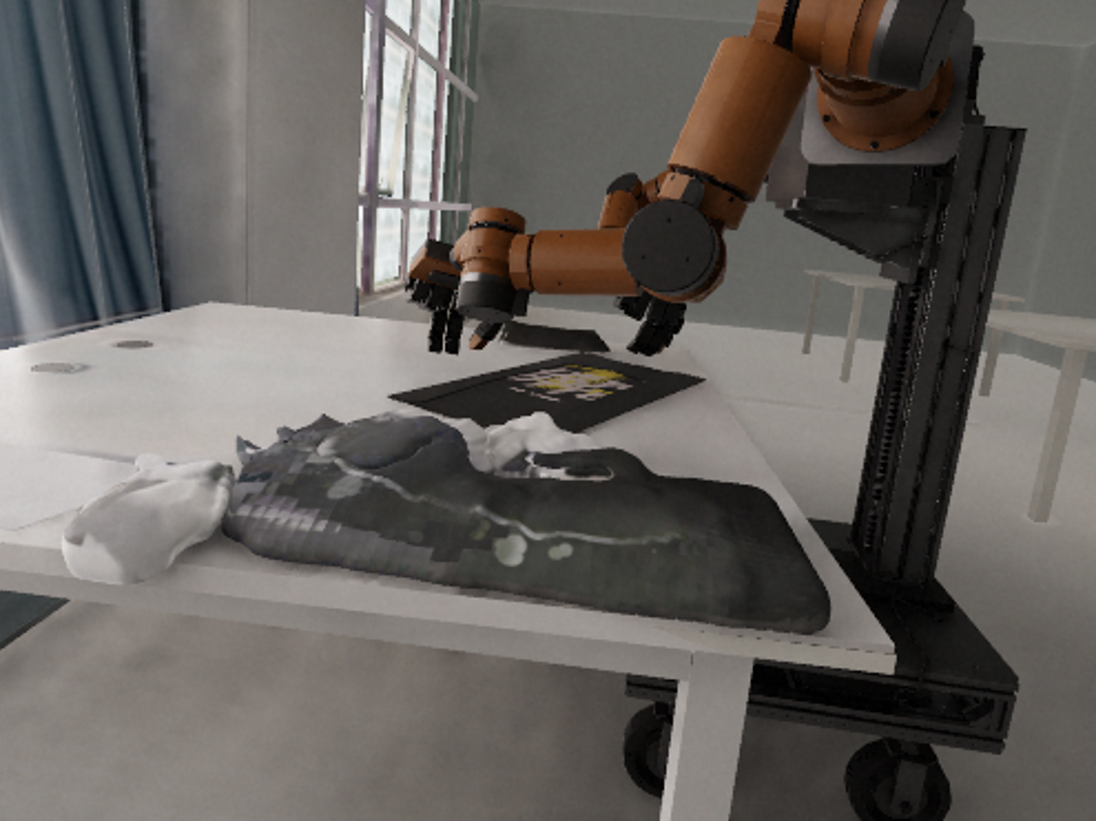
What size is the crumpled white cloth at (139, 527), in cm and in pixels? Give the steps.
Actual span: about 14.8 cm
Opposite edges: (82, 579), (214, 460)
Span in pixels = sqrt((214 - 82)^2 + (579 - 460)^2) = 178 px
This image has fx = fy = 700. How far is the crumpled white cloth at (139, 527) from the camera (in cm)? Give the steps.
Depth = focal length * actual span / span in pixels = 700 * 14.8 / 178 = 58.2 cm
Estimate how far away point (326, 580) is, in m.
0.565
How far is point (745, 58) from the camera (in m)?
0.729
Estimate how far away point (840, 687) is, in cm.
115.0
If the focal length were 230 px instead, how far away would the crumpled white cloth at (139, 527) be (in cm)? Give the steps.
Depth = focal length * actual span / span in pixels = 230 * 14.8 / 178 = 19.1 cm
